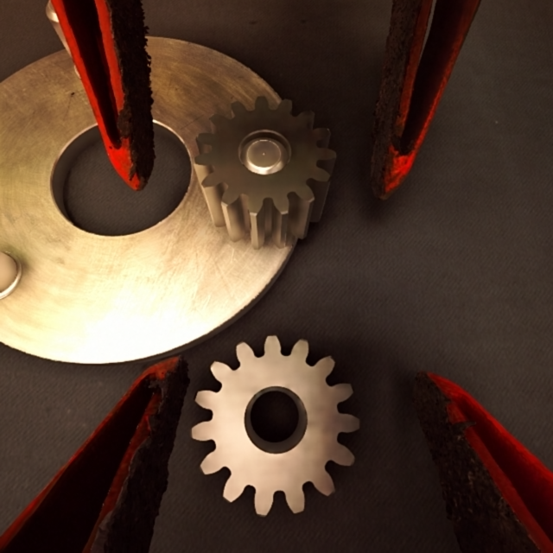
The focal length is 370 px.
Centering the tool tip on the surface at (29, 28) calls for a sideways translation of 5 inches to the left.
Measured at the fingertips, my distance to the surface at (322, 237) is 2 inches.
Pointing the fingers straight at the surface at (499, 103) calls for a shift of 3 inches to the right and 3 inches up.
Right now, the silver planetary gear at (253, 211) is 2 inches from the gripper tips.
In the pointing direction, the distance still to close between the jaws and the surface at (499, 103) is 4 inches.
